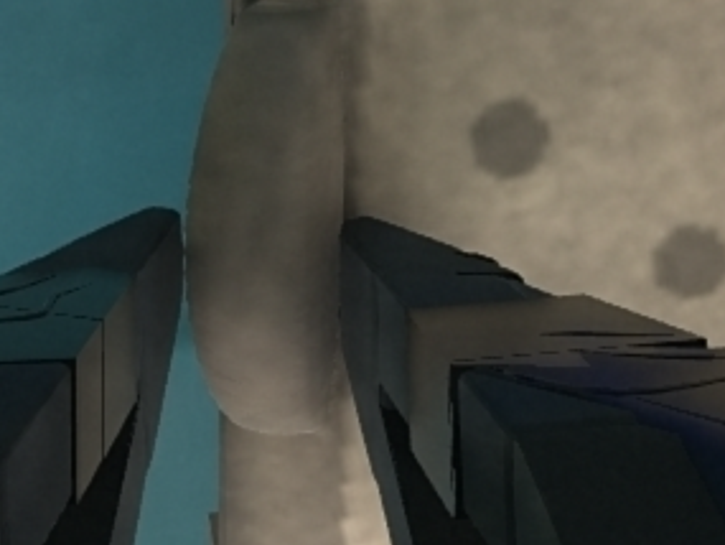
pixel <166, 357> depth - 16.5 cm.
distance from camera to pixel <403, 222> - 17.2 cm.
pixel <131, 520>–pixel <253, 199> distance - 3.2 cm.
